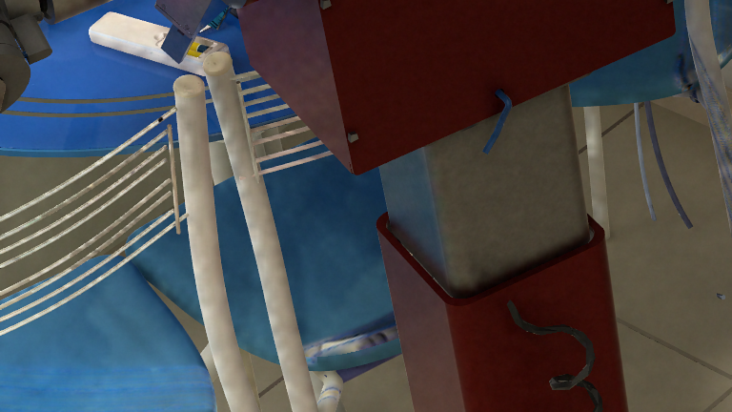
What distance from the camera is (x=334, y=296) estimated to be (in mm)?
2549

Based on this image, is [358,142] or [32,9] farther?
[358,142]

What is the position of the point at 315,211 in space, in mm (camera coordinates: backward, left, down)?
(-2658, 52, 5)

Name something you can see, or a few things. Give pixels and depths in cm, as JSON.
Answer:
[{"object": "chair", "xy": [90, 349], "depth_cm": 254.3}]

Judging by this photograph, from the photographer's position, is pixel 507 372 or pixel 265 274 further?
pixel 265 274

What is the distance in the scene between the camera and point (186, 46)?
2311 millimetres

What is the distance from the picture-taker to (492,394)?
77.78 inches

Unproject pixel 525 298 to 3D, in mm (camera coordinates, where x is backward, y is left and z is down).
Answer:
(-1941, -120, 69)

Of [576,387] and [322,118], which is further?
[576,387]

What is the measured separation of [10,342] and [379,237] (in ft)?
2.22

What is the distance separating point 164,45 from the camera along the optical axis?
7.647 ft

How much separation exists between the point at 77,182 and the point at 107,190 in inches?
48.12

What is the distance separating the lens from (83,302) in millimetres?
2604

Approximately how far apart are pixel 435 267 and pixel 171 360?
631mm

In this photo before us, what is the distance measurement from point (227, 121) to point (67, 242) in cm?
119.6

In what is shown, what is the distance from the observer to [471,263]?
1.91 meters

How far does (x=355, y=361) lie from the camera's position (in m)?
2.50

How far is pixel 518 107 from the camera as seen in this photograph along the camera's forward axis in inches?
73.05
